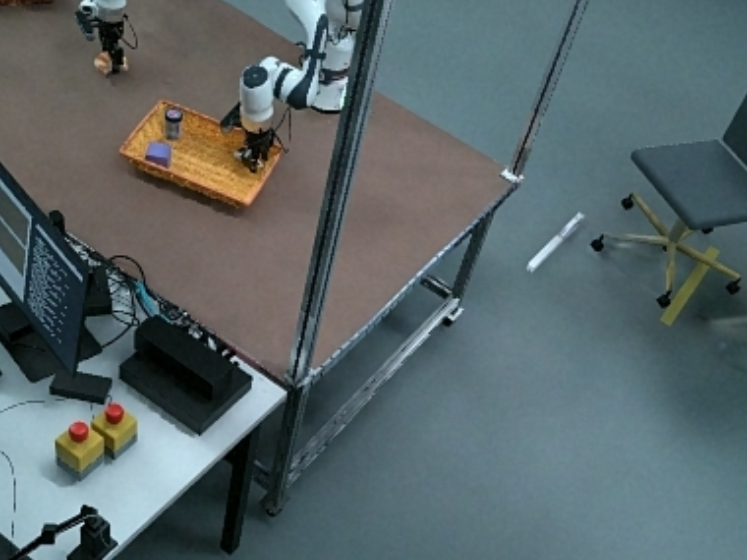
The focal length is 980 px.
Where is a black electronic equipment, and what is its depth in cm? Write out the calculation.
Pixel: (179, 382)
Edges: (133, 334), (233, 406)
Span in pixels = √((233 - 133)² + (406 - 334)²) = 123 px
True span ≈ 28.4 cm
Depth = focal length × true span / span in pixels = 980 × 28.4 / 123 = 226.3 cm
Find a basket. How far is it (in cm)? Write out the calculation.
Pixel: (193, 181)
Edges: (135, 128), (267, 180)
Span in pixels = √((267 - 135)² + (180 - 128)²) = 142 px
True span ≈ 39.9 cm
Depth = focal length × true span / span in pixels = 980 × 39.9 / 142 = 275.4 cm
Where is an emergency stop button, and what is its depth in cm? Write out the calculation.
Pixel: (75, 447)
Edges: (62, 434), (95, 467)
Span in pixels = √((95 - 62)² + (467 - 434)²) = 47 px
True span ≈ 10.4 cm
Depth = focal length × true span / span in pixels = 980 × 10.4 / 47 = 216.9 cm
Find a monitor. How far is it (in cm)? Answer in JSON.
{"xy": [2, 234], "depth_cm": 216.8}
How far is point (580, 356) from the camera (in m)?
3.705
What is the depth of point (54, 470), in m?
2.090
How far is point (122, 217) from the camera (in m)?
2.634
